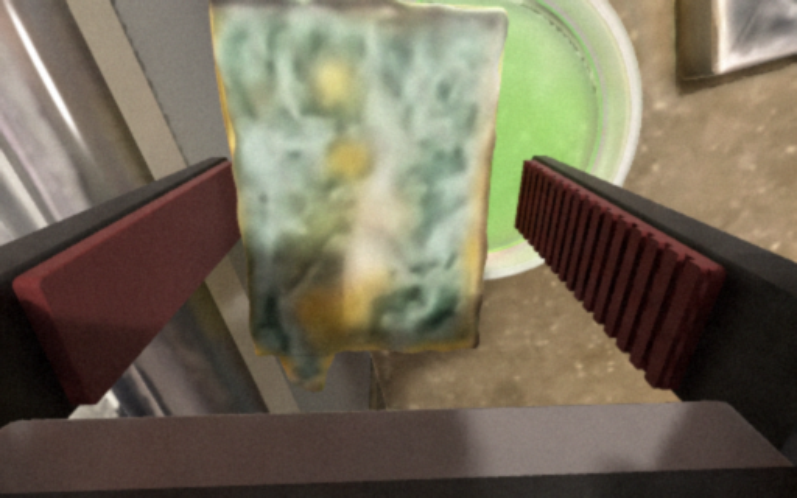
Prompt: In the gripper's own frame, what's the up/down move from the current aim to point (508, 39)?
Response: Up by 45 millimetres.

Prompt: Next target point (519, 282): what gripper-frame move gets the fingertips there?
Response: Right by 77 millimetres, down by 75 millimetres, forward by 62 millimetres.

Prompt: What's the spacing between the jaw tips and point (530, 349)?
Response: Roughly 159 millimetres.

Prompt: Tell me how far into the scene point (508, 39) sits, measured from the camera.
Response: Roughly 145 millimetres.

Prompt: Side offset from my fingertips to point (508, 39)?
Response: Right by 49 millimetres.

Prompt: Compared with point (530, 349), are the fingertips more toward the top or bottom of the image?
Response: Top.

